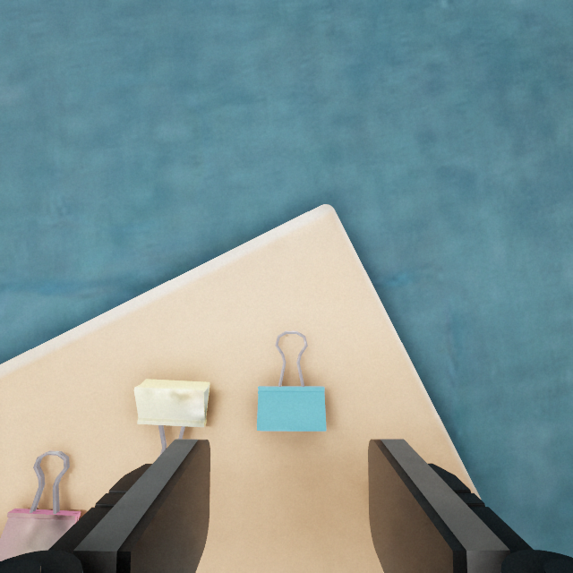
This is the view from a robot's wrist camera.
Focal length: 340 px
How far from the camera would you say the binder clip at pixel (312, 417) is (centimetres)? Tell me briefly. 12.4 centimetres.
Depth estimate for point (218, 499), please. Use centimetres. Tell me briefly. 13.1 centimetres from the camera.
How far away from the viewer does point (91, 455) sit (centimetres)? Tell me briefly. Close to 13.2 centimetres.
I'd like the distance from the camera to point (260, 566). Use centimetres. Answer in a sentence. I'd say 12.9 centimetres.
